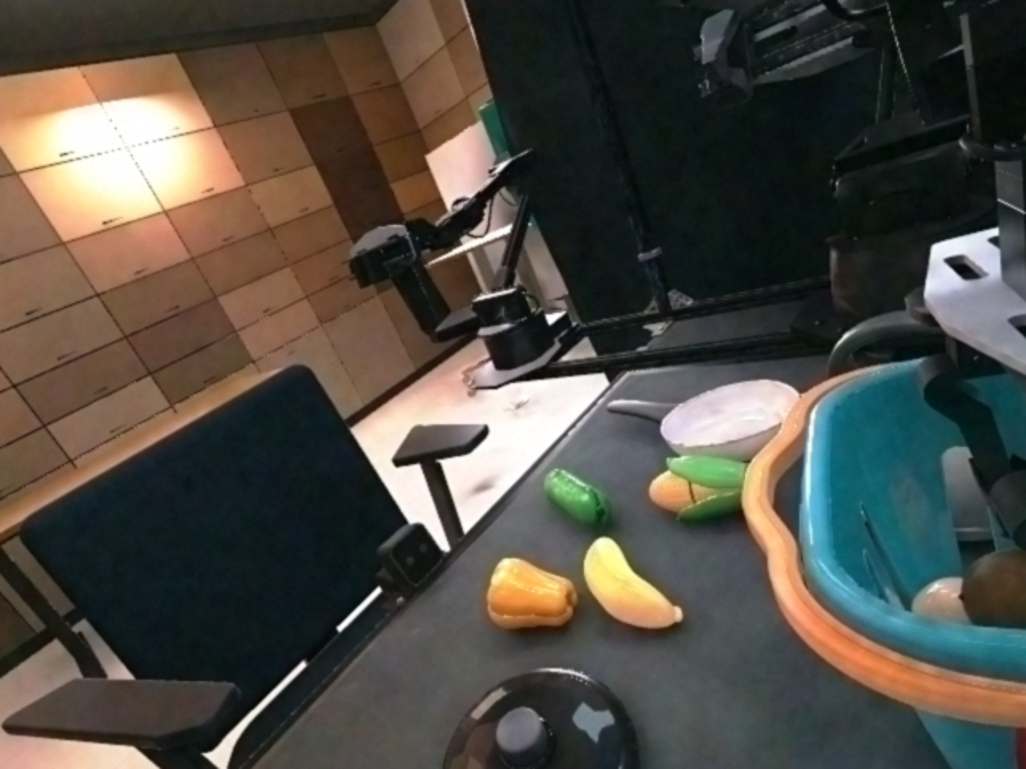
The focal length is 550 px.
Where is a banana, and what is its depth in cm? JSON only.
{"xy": [616, 589], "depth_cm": 35.4}
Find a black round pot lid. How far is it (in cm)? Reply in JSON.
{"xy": [527, 760], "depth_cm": 28.7}
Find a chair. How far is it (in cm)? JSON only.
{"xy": [265, 527], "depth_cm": 94.1}
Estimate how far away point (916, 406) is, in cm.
26.6
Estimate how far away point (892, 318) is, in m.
0.327
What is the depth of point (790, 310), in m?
0.710
